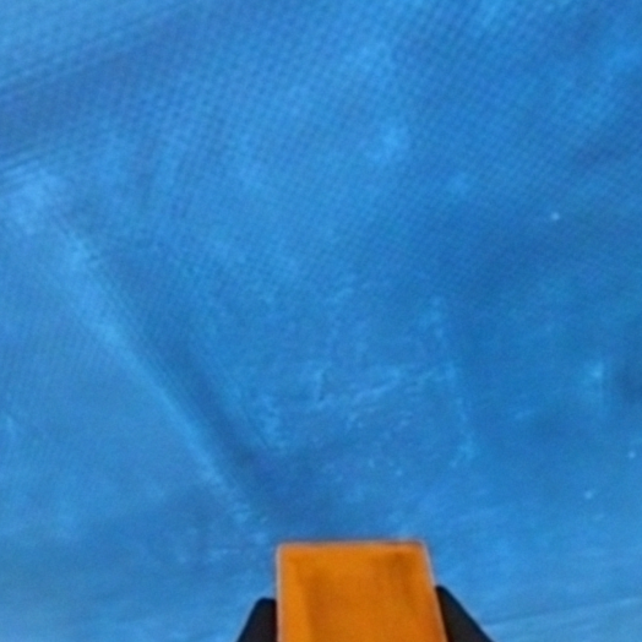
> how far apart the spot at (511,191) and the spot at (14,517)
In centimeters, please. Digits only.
18.3
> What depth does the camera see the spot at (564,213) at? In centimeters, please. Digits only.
13.6
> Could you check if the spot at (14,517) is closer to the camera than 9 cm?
no
